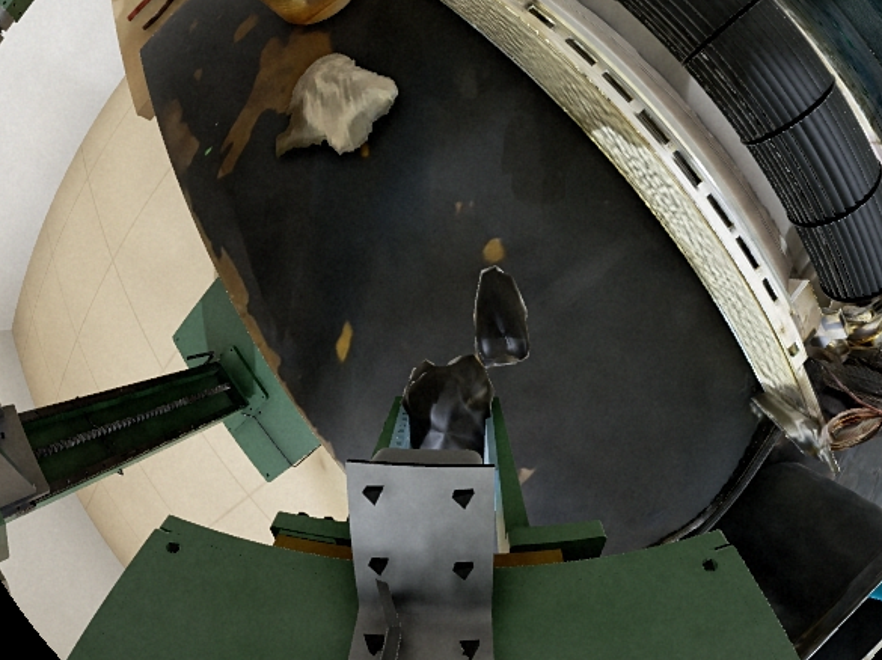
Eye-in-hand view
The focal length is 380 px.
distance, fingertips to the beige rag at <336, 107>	0.249 m.
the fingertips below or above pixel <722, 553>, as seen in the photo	Above.
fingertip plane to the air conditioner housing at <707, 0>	0.039 m.
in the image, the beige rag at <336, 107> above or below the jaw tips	Above.
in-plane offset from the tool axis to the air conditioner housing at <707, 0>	Right by 0.149 m, then up by 0.225 m.
